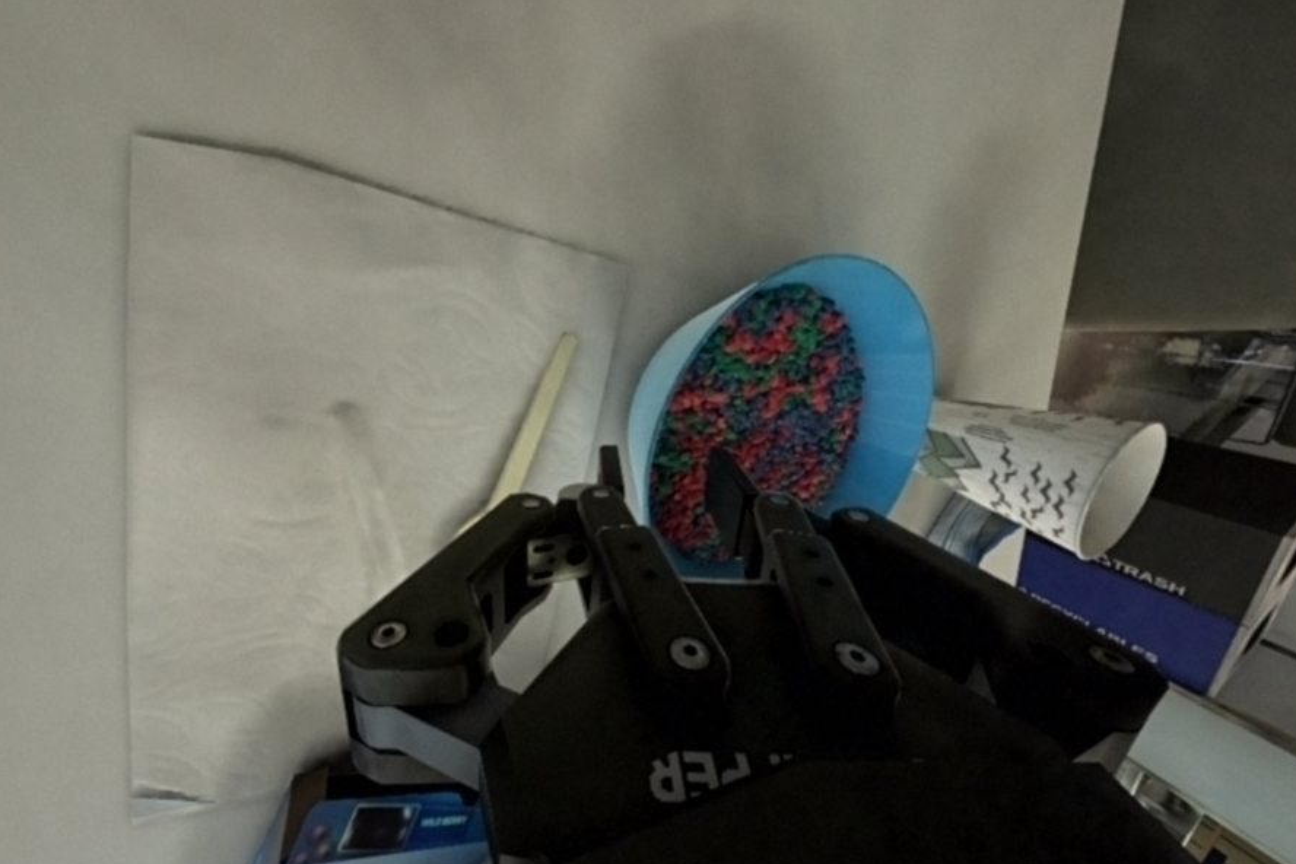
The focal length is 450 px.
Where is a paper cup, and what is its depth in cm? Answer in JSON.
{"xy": [1089, 464], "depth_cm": 25.1}
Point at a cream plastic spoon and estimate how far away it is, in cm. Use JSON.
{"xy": [515, 460], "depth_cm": 21.3}
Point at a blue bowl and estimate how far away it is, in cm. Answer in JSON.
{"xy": [874, 463], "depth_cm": 26.1}
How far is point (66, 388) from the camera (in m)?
0.149
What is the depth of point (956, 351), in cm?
35.4
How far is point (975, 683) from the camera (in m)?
0.086
